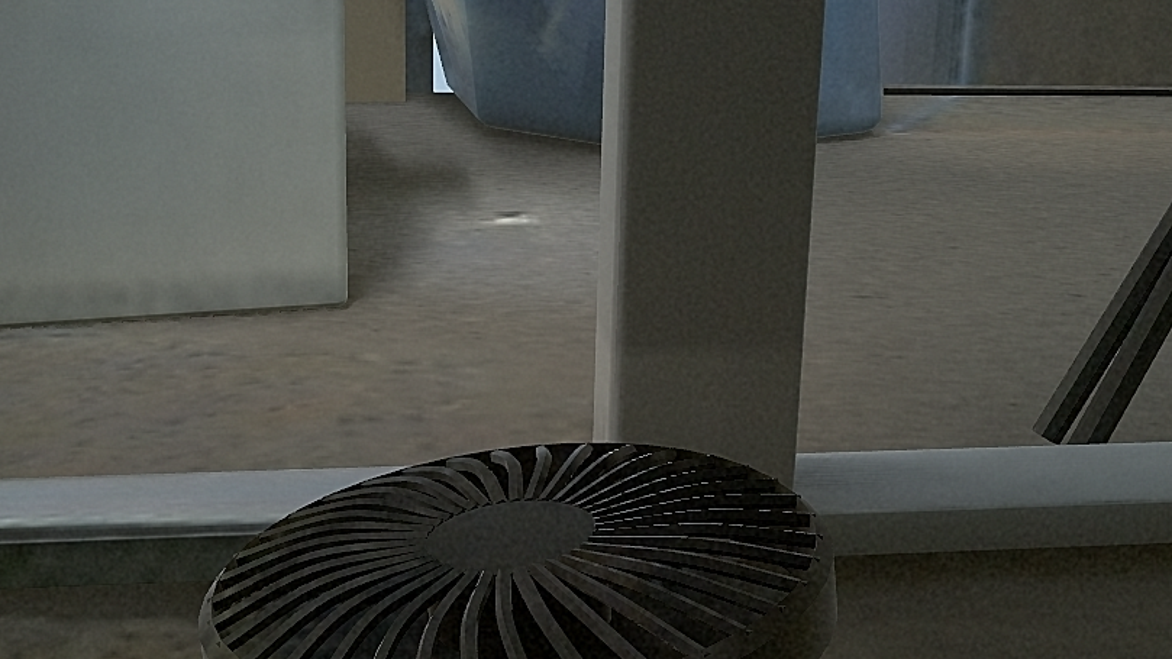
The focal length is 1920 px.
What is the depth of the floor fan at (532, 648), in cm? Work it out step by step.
Physical size ≈ 19.1 cm
Opposite edges: (201, 648), (825, 648)
Size in the image = 825 - 201 = 624 px
Depth = focal length * physical size / size in the image = 1920 * 19.1 / 624 = 58.8 cm
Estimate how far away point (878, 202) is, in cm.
151.3
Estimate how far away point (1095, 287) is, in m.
1.278
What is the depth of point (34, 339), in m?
1.118
